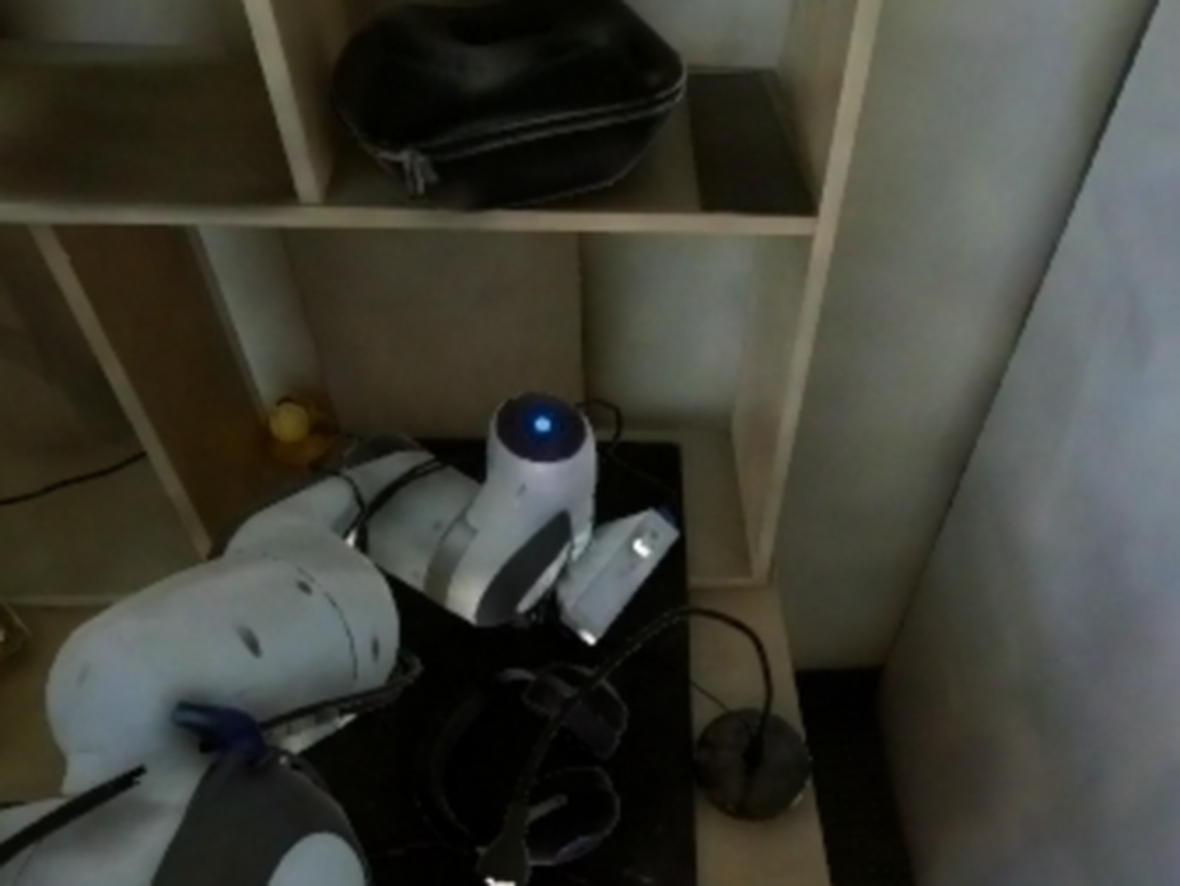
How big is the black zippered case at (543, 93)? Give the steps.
Physical span ~ 24.9 cm
Edge pixels: (341, 122), (685, 73)
Span in pixels = sqrt((685 - 341)**2 + (122 - 73)**2) = 347 px
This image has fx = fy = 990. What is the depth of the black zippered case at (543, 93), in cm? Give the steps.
Distance from the camera = focal length * physical span / span in pixels = 990 * 24.9 / 347 = 71.0 cm
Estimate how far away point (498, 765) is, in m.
1.008
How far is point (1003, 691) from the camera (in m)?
1.339
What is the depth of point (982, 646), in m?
1.408
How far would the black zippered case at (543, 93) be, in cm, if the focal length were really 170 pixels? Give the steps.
Distance from the camera = focal length * physical span / span in pixels = 170 * 24.9 / 347 = 12.2 cm
